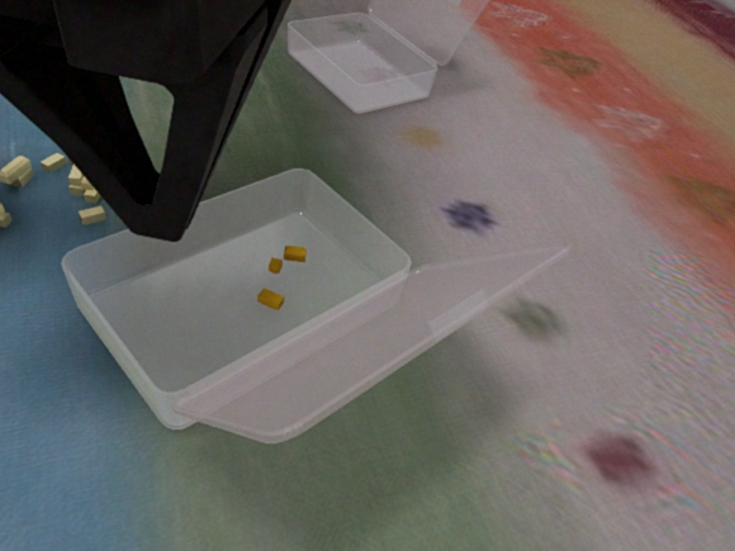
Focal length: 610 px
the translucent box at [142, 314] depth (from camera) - 0.200 m
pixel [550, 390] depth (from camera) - 0.203 m
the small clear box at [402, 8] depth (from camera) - 0.341 m
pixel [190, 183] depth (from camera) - 0.155 m
